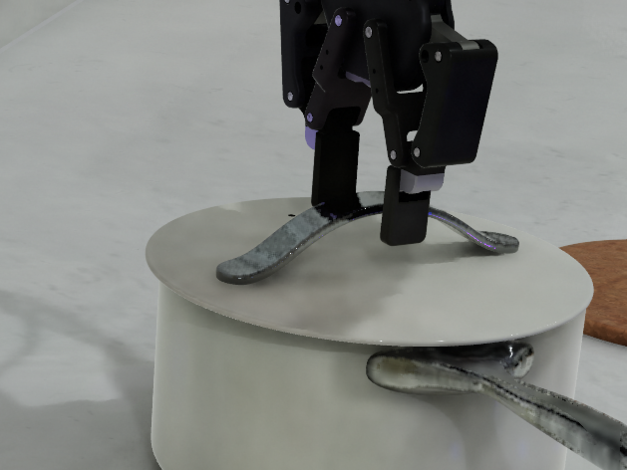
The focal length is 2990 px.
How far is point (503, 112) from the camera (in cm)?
210.2
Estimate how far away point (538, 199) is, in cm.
190.6
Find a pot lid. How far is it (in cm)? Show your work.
Position in the image: (214, 253)
Edge pixels: (145, 250), (592, 284)
Apparent span = √((592 − 145)² + (284 − 250)²) = 448 px
Physical span ≈ 21.0 cm
Depth = focal length × physical span ÷ apparent span = 2990 × 21.0 ÷ 448 = 140.2 cm
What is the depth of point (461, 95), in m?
1.327
